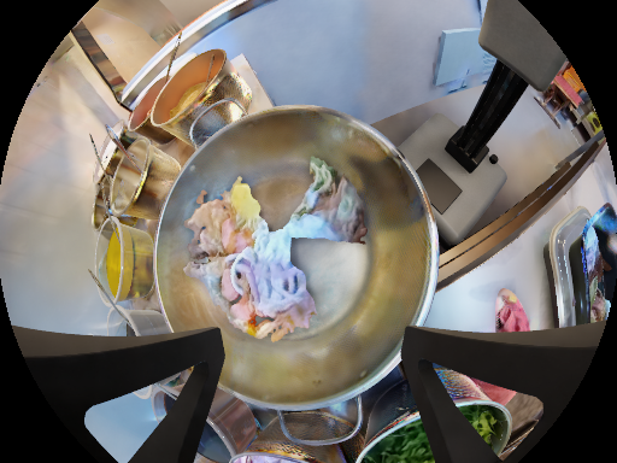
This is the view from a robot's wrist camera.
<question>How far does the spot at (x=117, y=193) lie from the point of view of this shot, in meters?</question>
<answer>around 0.322 m</answer>
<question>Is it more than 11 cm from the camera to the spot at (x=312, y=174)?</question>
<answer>yes</answer>
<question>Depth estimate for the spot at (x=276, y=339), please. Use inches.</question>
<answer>around 9.9 in</answer>
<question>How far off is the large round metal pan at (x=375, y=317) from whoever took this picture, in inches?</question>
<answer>around 8.0 in</answer>
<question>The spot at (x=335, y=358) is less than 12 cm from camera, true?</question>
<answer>no</answer>
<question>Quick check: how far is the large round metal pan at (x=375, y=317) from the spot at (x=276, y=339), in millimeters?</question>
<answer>around 131 mm</answer>
